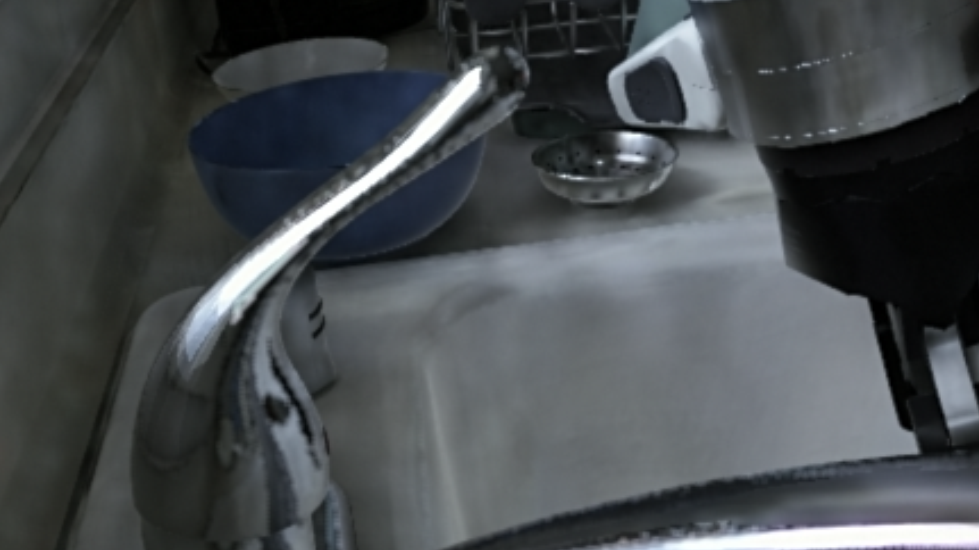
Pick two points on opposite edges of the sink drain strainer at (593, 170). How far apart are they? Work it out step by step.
Real span ~ 7.0 cm
Edge pixels: (538, 170), (669, 170)
Span in pixels = 669 - 538 = 131 px
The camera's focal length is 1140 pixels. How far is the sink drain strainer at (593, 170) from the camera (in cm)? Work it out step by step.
Depth = focal length * real span / span in pixels = 1140 * 7.0 / 131 = 60.9 cm
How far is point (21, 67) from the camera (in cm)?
60.4
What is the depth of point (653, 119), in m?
0.392
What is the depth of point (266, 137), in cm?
70.4
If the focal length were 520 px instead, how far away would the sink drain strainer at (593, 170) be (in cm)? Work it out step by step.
Depth = focal length * real span / span in pixels = 520 * 7.0 / 131 = 27.8 cm
